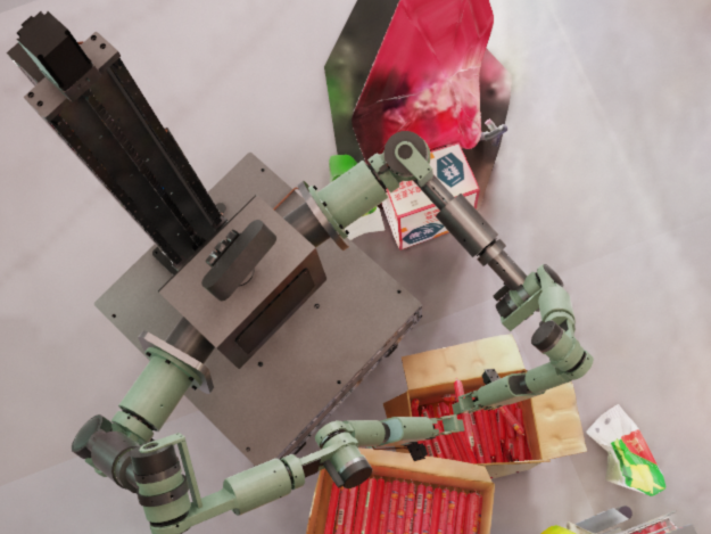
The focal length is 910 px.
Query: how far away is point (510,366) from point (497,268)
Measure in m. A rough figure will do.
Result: 0.4 metres
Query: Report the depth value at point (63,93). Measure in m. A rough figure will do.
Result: 1.3 metres
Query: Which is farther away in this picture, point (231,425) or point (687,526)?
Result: point (231,425)
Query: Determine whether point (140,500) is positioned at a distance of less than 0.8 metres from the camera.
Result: no
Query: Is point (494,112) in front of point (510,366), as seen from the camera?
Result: no
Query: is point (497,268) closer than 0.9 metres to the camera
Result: no
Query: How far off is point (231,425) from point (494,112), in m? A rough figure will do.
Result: 1.2 metres
